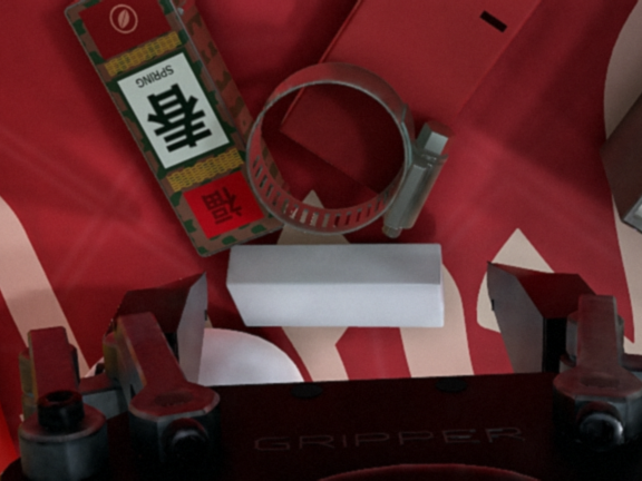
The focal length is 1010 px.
A straight line from the steel hose clamp at pixel <398, 202> to pixel <484, 472> would be five inches long.
Behind pixel <484, 472>, at a greater camera distance, sits the steel hose clamp at pixel <398, 202>, by five inches.
From the lens, the white block at pixel <412, 272> is about nine inches away.
